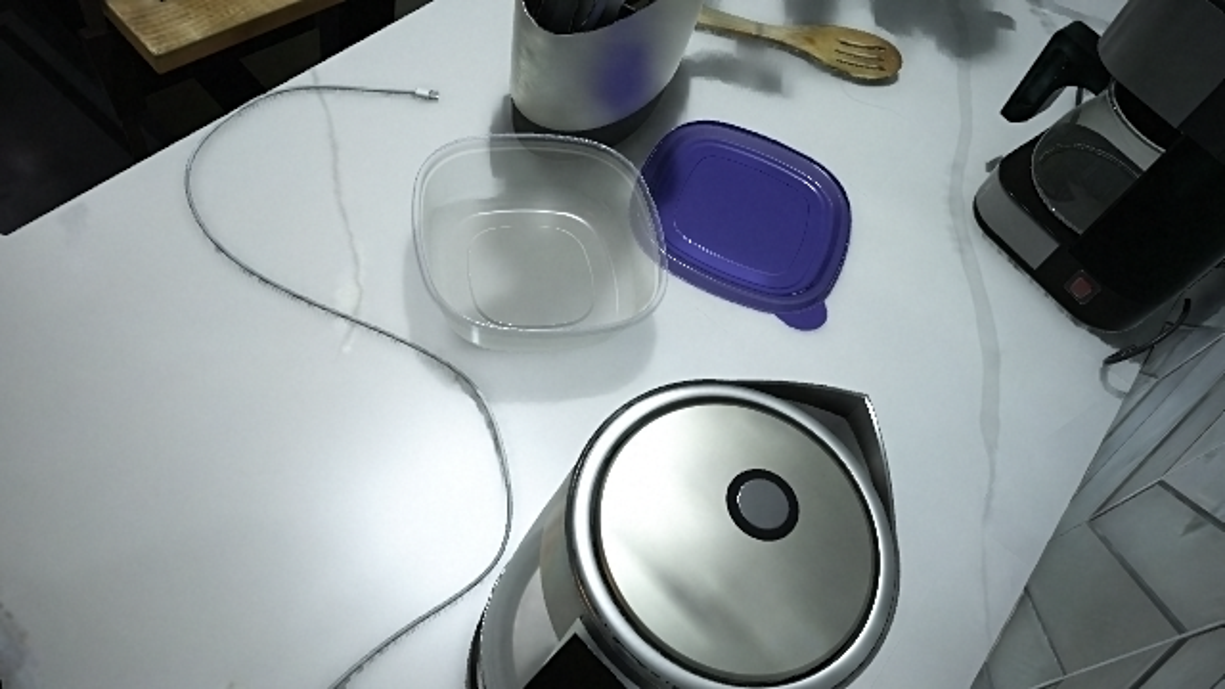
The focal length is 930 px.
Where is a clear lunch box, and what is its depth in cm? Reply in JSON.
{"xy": [586, 209], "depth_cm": 69.5}
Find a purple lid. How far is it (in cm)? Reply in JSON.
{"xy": [770, 247], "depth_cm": 71.9}
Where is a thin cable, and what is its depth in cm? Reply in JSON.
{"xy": [504, 460], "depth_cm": 57.2}
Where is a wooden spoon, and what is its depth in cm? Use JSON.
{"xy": [879, 52], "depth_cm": 86.3}
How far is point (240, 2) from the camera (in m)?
1.004
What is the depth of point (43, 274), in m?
0.582
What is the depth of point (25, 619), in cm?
48.0
